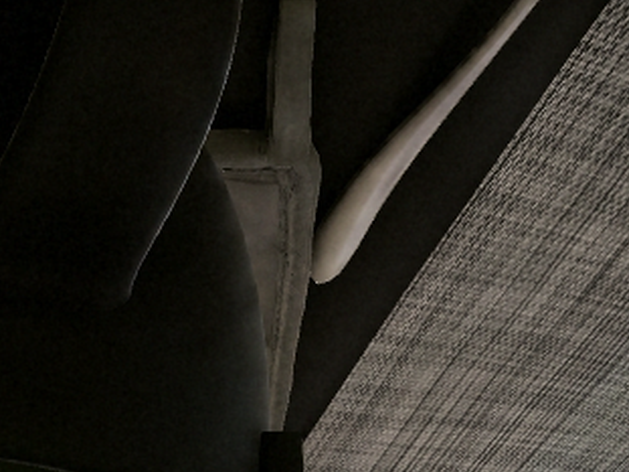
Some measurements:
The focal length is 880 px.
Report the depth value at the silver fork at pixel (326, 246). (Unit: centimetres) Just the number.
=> 25.7
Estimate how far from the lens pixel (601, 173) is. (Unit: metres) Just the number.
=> 0.273
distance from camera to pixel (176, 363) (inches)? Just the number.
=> 4.0
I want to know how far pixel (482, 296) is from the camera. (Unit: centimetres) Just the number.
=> 29.6
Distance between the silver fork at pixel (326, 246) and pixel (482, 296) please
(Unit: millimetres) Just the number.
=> 67
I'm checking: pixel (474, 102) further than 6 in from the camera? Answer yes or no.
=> yes
